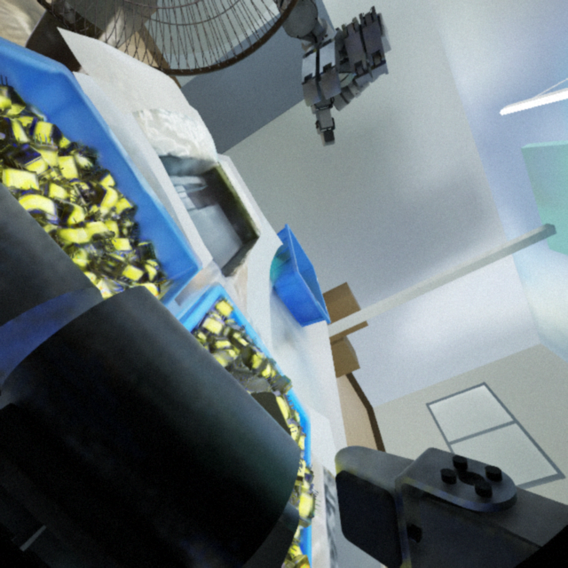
Pick the nearer of the spot at x=55, y=28 and the blue bin seen at x=290, y=288. Answer: the spot at x=55, y=28
Which one's further back, the spot at x=217, y=169 or the spot at x=264, y=557? Answer: the spot at x=217, y=169
Estimate how far from the lens the spot at x=19, y=175 is. Roughly is fine. Don't use digits. Answer: twenty centimetres
Tell me the distance between the spot at x=55, y=28 and the blue bin seen at x=290, y=288. Roughly is fine. Don't use digits. Answer: seventy-three centimetres
Judging from the image, how far is the spot at x=217, y=169 from the spot at x=42, y=67? Roughly is fine. Don't use digits. Answer: forty-six centimetres
